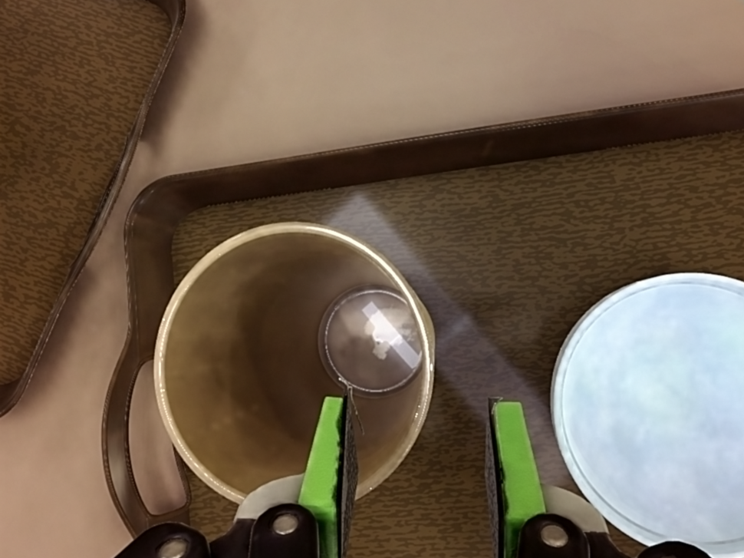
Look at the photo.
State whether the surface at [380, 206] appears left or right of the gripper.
left
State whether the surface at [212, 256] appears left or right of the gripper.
left
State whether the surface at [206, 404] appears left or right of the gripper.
left
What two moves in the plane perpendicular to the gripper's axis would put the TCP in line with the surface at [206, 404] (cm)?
7.5 cm to the left and 2.6 cm down
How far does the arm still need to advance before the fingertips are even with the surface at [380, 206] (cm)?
about 20.9 cm
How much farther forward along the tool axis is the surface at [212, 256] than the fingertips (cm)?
about 4.8 cm
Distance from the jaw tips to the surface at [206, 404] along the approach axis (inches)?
about 1.9 in
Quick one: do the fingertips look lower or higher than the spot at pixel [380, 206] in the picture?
lower
